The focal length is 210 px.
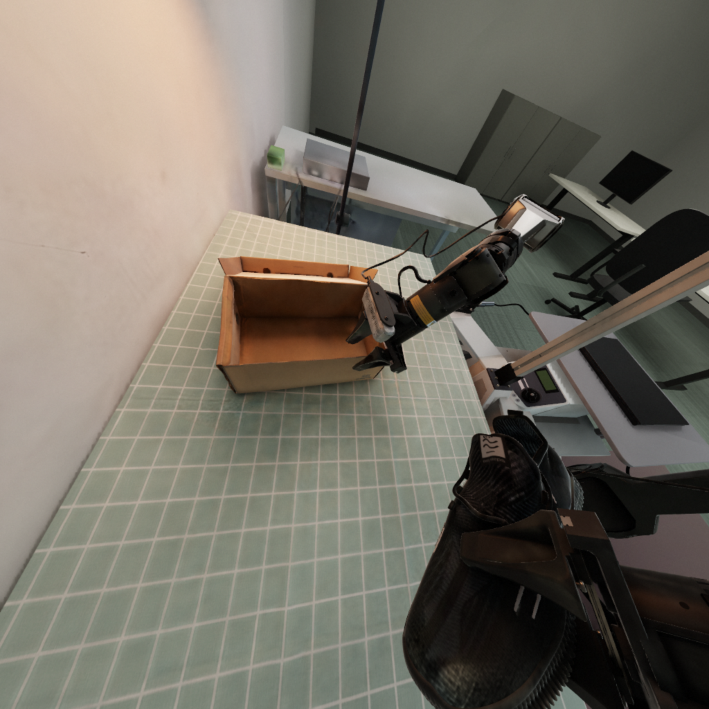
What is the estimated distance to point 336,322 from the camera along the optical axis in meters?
0.602

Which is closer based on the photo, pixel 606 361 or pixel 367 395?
pixel 367 395

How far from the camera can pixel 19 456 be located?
0.260m

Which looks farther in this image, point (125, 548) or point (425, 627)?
point (125, 548)

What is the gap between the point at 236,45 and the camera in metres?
0.703

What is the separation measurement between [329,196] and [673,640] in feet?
6.175

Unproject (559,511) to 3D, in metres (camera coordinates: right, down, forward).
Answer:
(0.140, 0.107, 0.144)

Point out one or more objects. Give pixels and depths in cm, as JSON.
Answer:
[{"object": "laptop computer", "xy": [634, 384], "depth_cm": 67.8}]

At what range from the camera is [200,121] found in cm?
55.2

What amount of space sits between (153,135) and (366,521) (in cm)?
83.4

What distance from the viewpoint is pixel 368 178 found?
3.409 ft

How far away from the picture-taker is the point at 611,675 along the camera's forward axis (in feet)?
0.451

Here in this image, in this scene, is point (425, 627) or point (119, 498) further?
point (119, 498)

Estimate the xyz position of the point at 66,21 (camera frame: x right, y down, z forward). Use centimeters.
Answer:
(-35.5, -41.0, 26.1)

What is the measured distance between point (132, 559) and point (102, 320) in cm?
36.0

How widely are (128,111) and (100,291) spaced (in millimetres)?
306

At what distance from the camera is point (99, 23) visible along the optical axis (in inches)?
11.66

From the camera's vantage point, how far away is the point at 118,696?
0.792 ft
